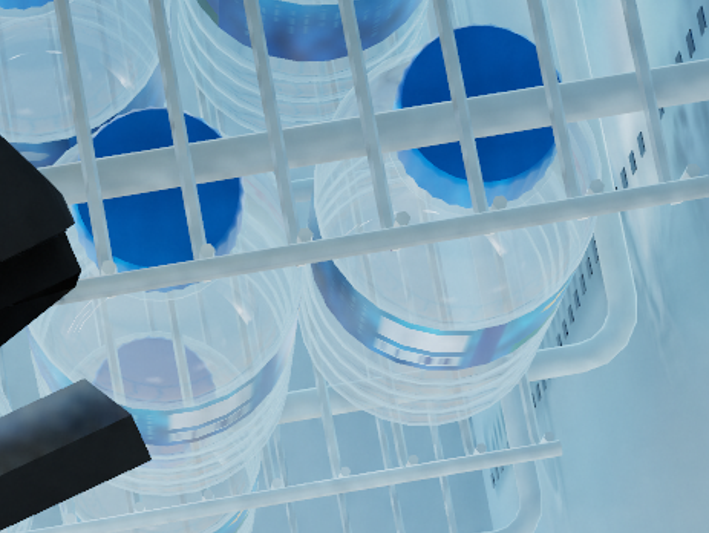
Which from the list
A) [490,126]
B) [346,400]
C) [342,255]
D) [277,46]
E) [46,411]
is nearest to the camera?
[46,411]

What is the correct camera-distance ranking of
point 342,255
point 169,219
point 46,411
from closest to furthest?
point 46,411
point 342,255
point 169,219

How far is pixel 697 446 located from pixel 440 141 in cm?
23.7

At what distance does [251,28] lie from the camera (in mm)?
549

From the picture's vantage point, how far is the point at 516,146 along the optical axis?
1.971 feet

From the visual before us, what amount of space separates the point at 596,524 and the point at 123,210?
377mm

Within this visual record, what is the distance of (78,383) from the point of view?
1.499 ft

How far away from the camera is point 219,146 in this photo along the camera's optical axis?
21.50 inches

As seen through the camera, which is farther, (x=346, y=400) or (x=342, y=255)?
(x=346, y=400)

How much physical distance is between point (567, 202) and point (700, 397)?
245 millimetres

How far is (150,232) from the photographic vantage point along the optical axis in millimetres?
594

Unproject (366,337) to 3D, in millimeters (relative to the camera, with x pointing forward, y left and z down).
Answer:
(687, -2, 14)

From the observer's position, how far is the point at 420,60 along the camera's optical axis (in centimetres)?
60.3

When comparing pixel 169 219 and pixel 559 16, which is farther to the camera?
pixel 559 16

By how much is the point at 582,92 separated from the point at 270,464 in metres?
0.229

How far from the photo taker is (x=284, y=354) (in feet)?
2.206

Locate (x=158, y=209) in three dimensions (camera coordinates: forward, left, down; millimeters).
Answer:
(595, 34, -10)

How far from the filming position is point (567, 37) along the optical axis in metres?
0.790

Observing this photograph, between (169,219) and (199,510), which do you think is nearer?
(169,219)

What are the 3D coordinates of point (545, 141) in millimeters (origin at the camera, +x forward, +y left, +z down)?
(601, -33, -22)

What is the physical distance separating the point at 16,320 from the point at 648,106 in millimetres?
143

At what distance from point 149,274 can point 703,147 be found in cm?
22.0

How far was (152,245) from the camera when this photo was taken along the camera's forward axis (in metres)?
0.594
